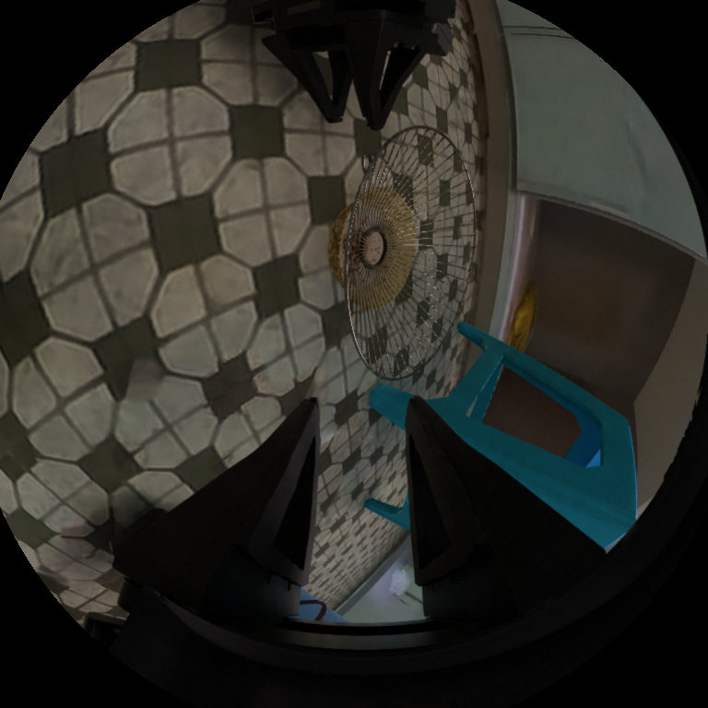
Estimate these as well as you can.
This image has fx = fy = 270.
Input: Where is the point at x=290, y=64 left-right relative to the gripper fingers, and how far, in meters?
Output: Left 0.043m.
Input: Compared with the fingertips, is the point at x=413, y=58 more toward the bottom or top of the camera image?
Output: Top.
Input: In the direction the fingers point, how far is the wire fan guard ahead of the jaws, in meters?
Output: 0.079m.
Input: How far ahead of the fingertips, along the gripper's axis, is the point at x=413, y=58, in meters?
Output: 0.102m.
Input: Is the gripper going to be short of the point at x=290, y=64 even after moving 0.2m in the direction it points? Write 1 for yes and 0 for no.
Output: 0
